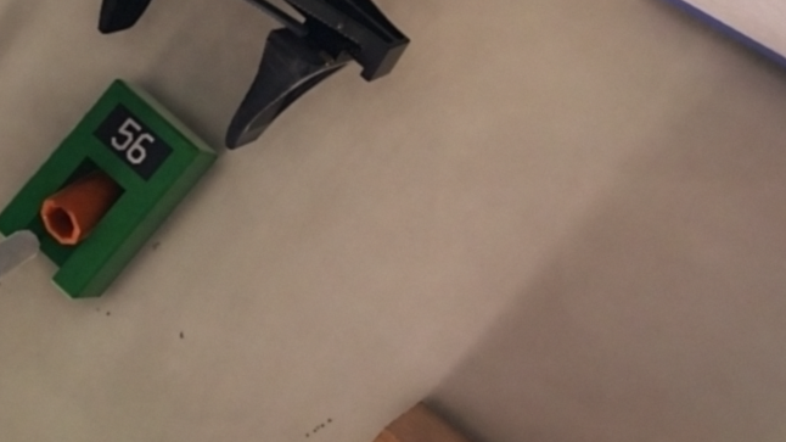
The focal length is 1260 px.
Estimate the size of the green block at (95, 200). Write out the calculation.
Physical size ≈ 9.7 cm
Edge pixels: (48, 256), (171, 113)
Size in the image = √((171 - 48)² + (256 - 113)²) = 189 px
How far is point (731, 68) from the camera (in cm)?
61.0
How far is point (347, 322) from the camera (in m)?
0.608
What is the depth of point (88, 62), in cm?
63.8
